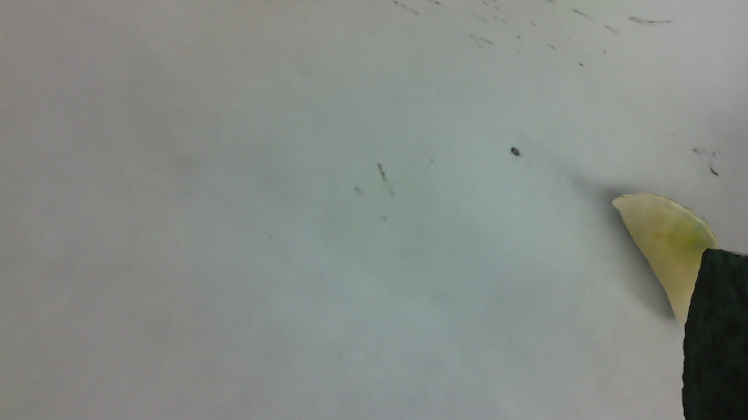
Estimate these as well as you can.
Prompt: Calculate the end-effector-frame translation, excluding approach, that aligns the gripper with pixel (x=403, y=399).
A) right: 0.4 in / up: 4.3 in B) right: 0.4 in / down: 4.3 in
Response: B

Prompt: How far left or right should I steer the arm to line up with pixel (x=230, y=176)?
A) left: 2.0 in B) right: 2.0 in
Response: A

Prompt: If you want to line up with pixel (x=222, y=124), is it a left or a right move?
A) right B) left
Response: B

Prompt: What's the approach distance from the fingertips to pixel (x=403, y=399)?
A) 6.7 in B) 4.7 in
Response: A

